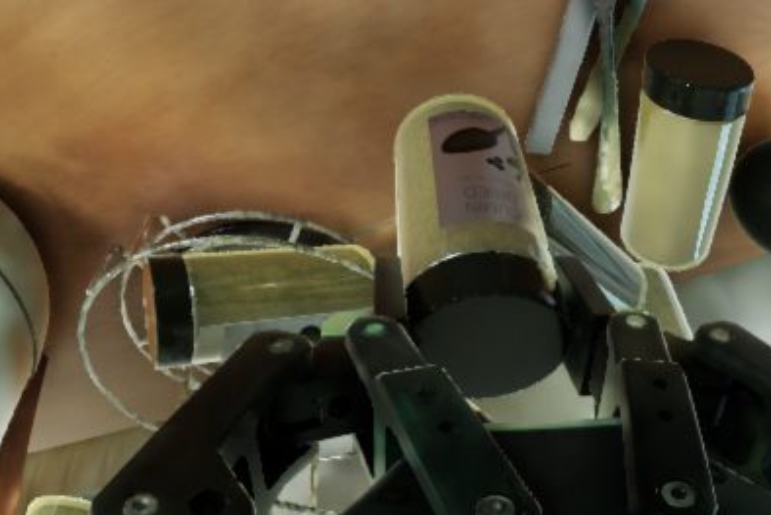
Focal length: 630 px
Prompt: The wire rack at (259, 230): still ahead of the fingertips after they advance 0.3 metres in the direction they face?
Response: No

Prompt: am I lined up on the wire rack at (259, 230) to within 0.03 metres
Response: No

